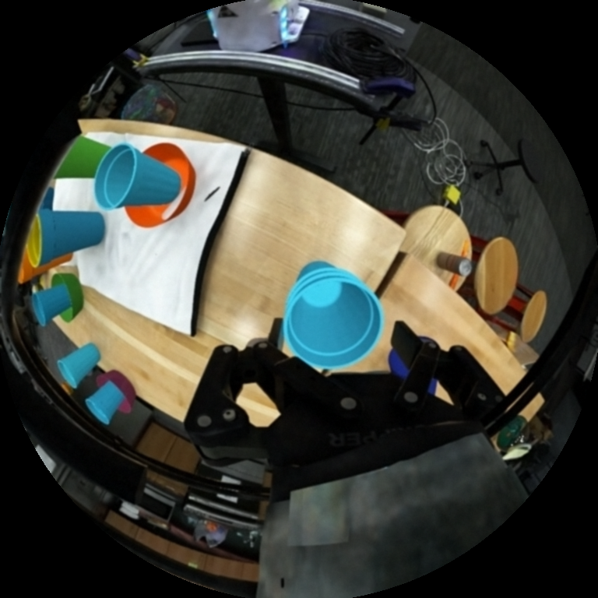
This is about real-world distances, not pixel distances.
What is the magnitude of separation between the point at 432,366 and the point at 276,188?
10.32 inches

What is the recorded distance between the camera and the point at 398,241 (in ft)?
0.890

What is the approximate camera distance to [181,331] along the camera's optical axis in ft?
1.003

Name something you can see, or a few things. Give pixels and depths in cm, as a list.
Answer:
- green bowl (75, 306): 27.1 cm
- light blue cup (332, 306): 25.6 cm
- orange bowl (148, 219): 23.3 cm
- stool (497, 290): 59.3 cm

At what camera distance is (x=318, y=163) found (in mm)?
1000

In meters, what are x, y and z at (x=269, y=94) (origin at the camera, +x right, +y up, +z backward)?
(-0.088, 0.597, -0.399)

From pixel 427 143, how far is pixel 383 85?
4.434 feet

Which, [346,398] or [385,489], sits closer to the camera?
[385,489]

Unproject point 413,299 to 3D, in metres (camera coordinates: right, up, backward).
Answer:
(0.182, -0.001, -0.300)

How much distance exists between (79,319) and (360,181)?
1.453 metres

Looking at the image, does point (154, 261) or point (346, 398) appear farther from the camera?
point (154, 261)

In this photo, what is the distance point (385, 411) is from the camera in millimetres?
67

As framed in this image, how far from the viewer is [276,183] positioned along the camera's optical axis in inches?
9.76

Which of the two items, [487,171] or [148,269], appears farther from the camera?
[487,171]

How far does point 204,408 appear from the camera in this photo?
0.064 m

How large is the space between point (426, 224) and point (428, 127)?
1208 millimetres

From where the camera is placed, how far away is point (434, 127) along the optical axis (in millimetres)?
929

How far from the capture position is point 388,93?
19.7 centimetres
